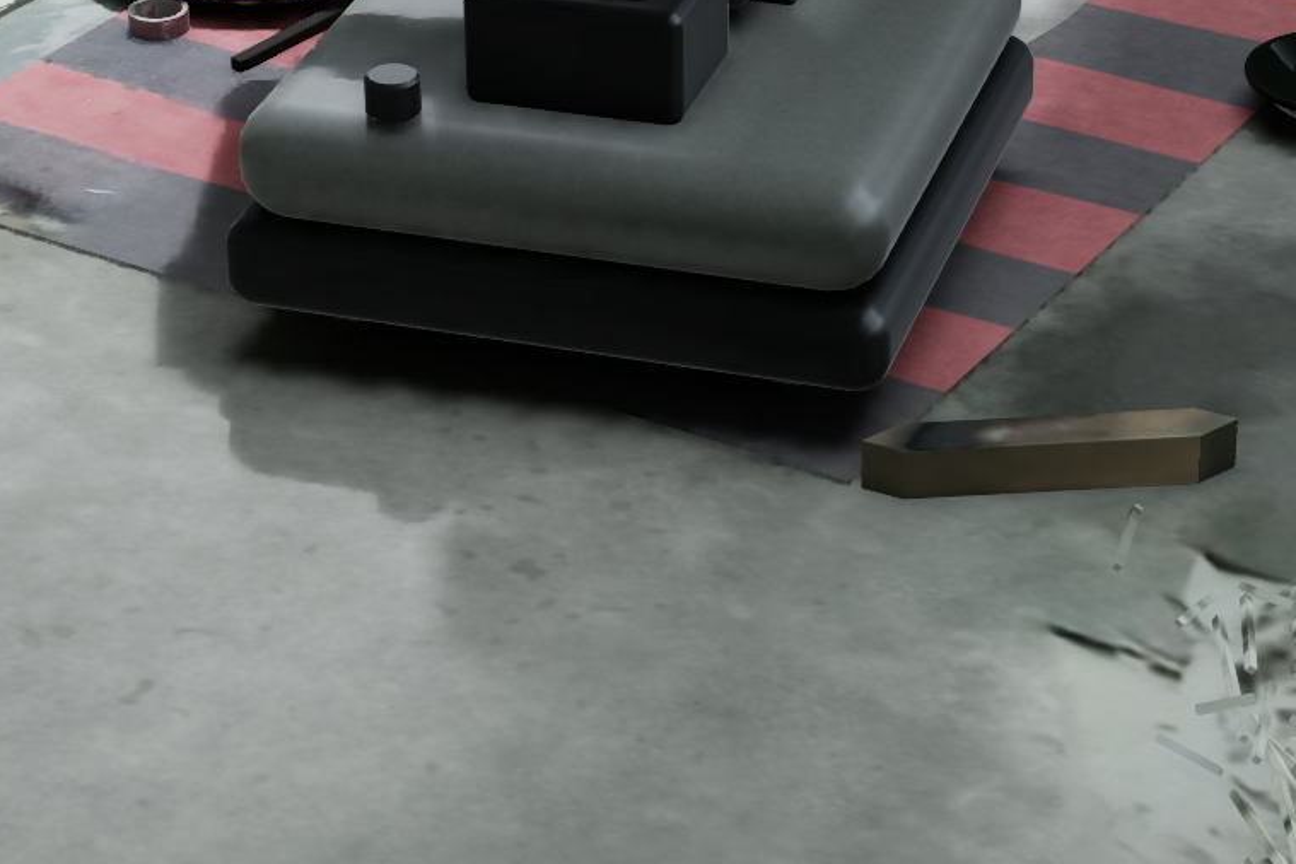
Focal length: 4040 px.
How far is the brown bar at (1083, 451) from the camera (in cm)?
273.6
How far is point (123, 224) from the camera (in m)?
3.131
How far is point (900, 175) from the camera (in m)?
2.770
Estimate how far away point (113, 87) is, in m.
3.353
